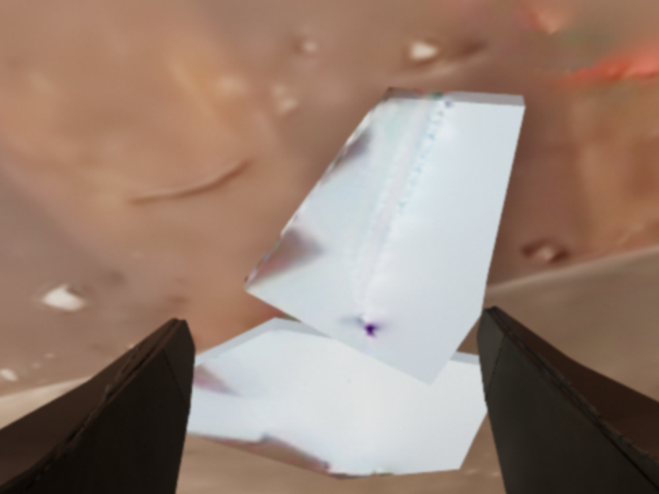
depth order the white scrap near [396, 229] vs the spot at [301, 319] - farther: the spot at [301, 319]
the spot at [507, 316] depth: 13.8 cm
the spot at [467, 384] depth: 18.6 cm
